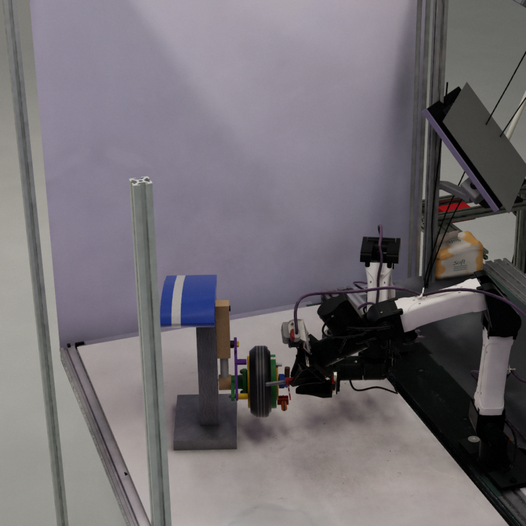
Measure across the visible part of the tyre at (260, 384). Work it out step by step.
True size ≈ 16.4 cm
Edge pixels: (259, 345), (261, 418)
Apparent size = √((261 - 259)² + (418 - 345)²) = 73 px
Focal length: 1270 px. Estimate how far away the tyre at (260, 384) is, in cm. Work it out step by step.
Depth = focal length · true size / apparent size = 1270 · 16.4 / 73 = 285.3 cm
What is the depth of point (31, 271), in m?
3.33
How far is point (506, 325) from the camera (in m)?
2.65
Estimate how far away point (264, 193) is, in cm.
345.3
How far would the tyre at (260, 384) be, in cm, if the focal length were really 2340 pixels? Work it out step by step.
Depth = focal length · true size / apparent size = 2340 · 16.4 / 73 = 525.7 cm
